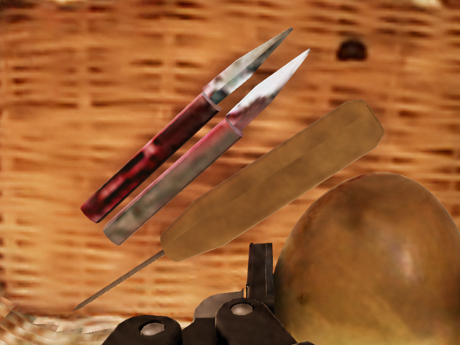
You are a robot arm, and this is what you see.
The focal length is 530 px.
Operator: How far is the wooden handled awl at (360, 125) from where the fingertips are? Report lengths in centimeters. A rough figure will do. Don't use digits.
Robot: Five centimetres.
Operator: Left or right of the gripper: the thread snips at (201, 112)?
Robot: Left.
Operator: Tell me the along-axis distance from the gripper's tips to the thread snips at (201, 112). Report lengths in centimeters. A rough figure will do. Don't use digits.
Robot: Four centimetres.
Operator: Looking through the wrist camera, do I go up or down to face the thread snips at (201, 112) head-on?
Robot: Up.
